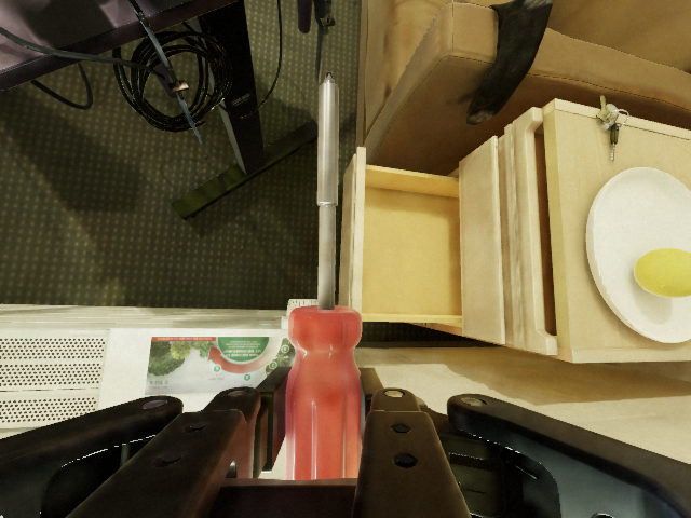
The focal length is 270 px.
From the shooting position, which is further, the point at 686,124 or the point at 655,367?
the point at 655,367

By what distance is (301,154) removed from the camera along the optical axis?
1082mm

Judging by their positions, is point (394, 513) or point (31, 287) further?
point (31, 287)

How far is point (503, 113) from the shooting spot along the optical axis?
57.4 centimetres

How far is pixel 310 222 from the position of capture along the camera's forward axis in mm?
1056

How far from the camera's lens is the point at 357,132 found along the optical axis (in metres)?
1.00

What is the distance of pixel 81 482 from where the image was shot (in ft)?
0.18

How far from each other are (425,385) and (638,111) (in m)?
0.71

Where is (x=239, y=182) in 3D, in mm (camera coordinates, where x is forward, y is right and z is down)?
(943, -371, -265)

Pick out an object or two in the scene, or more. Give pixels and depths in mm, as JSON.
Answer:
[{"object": "keys", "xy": [607, 110], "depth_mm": 432}, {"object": "dark sock", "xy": [511, 71], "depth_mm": 450}, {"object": "red screwdriver", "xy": [311, 416], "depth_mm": 92}, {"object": "yellow lemon", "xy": [651, 266], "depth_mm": 369}]

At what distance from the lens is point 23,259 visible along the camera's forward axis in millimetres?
841

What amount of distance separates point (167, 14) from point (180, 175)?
2.525ft

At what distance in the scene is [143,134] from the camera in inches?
37.84

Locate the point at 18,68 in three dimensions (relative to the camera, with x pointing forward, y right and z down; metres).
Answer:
(0.268, -0.323, -0.189)

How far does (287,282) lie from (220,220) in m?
0.33

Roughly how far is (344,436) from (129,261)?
3.566 feet

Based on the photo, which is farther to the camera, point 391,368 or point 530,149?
point 391,368

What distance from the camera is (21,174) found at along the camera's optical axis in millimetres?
867
